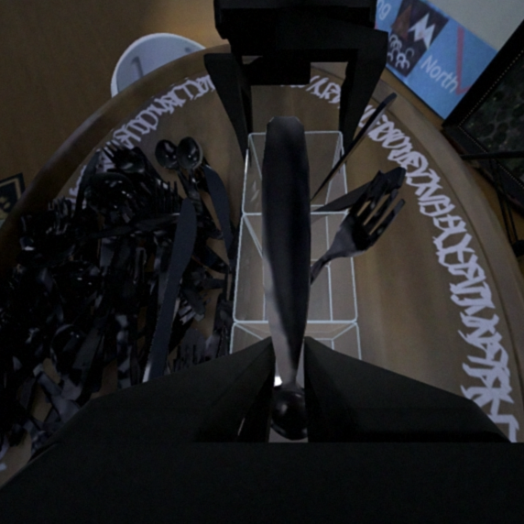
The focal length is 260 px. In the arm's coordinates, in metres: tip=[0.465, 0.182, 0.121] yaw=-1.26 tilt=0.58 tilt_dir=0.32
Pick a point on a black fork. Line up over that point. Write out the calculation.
Black fork: pixel (354, 229)
Going straight down, the gripper lands at: (293, 355)
Gap right in the picture ≈ 0.038 m
Gap up in the picture ≈ 0.072 m
Picture right, in the arm's axes = (cos(yaw), sin(yaw)) = (cos(-1.26), sin(-1.26)) = (0.306, -0.952)
Picture up, in the arm's axes = (-sin(yaw), cos(yaw)) = (0.952, 0.306)
Move = gap right * picture right + gap up * picture up = 0.038 * (0.306, -0.952) + 0.072 * (0.952, 0.306) = (0.080, -0.014) m
Target = tip + move = (0.465, 0.182) + (0.080, -0.014) = (0.545, 0.168) m
Length of the move = sqrt(0.080^2 + (-0.014)^2) = 0.081 m
Lined up before the move (within 0.02 m)? 0.081 >= 0.02, so no
